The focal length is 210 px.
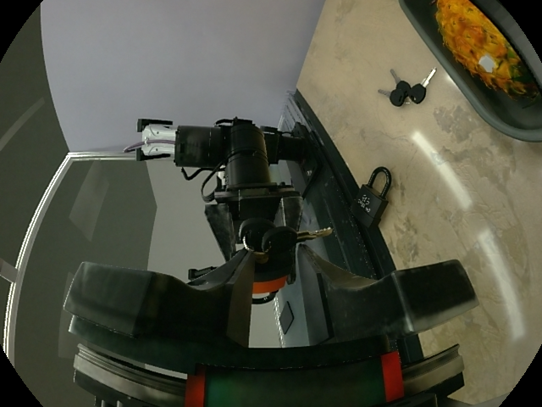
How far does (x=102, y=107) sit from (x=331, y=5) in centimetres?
83.5

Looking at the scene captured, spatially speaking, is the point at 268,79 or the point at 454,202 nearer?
the point at 454,202

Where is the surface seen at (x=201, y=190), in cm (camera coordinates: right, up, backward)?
(-8.2, 1.6, -23.9)

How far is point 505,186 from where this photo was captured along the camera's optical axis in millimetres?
110

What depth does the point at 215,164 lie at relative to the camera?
258mm

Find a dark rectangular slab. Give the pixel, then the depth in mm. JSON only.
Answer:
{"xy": [286, 312], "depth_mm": 606}

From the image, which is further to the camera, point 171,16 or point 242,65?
point 242,65

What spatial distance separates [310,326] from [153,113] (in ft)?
2.65

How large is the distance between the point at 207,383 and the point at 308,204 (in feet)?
1.68

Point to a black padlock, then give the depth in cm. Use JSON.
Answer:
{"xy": [366, 203], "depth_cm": 29.2}

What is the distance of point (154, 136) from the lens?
1.173 ft

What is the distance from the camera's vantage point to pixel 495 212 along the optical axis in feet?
0.40

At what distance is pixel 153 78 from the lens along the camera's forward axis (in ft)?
1.77

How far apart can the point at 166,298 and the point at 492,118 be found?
0.21 m

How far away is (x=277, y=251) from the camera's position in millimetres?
136

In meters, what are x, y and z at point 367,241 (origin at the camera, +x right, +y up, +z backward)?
(0.162, -0.064, -0.327)

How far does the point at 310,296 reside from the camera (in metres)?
0.10

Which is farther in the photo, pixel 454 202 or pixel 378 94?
pixel 378 94

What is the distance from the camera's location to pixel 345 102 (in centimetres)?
37.8
